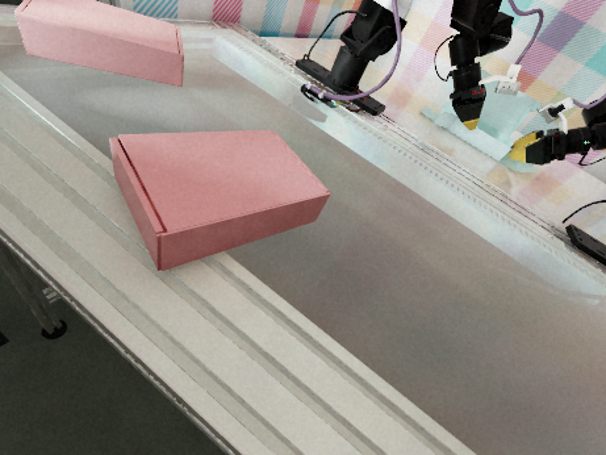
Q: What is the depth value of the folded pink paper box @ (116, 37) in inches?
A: 12.2 in
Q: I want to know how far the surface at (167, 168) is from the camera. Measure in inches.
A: 8.1 in
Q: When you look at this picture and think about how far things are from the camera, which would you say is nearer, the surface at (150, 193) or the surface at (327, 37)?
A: The surface at (150, 193)
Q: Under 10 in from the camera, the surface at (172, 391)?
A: Yep
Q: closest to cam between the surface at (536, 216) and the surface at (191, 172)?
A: The surface at (191, 172)
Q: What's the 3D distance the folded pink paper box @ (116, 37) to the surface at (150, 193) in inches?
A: 9.8 in
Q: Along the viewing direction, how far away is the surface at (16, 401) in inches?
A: 26.8 in
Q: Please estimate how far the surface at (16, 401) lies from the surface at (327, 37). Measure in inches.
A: 55.3 in
